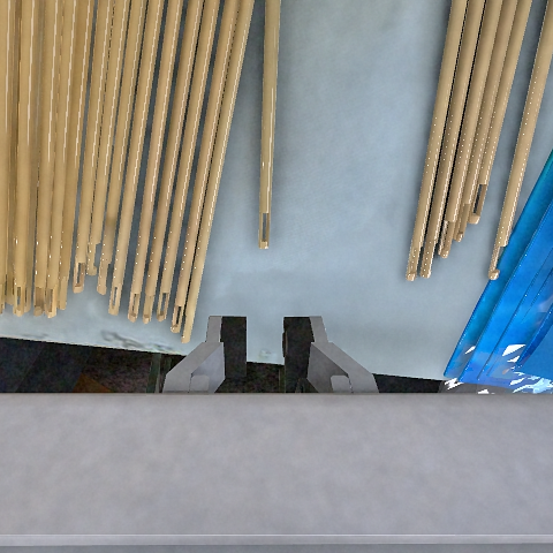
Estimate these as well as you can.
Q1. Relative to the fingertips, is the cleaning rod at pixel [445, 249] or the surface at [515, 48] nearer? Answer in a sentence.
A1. For the cleaning rod at pixel [445, 249] versus the surface at [515, 48], the item nearer the tool tip is the cleaning rod at pixel [445, 249].

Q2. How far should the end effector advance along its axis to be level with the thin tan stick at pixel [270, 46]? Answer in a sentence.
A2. The fingertips would draw even with the thin tan stick at pixel [270, 46] after a forward move of 6.6 centimetres.

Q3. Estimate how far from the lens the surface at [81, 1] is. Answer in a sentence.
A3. The surface at [81, 1] sits 16.1 centimetres from the camera.

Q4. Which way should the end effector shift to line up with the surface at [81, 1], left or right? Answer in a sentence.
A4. In this image, the surface at [81, 1] sits on the gripper's left.

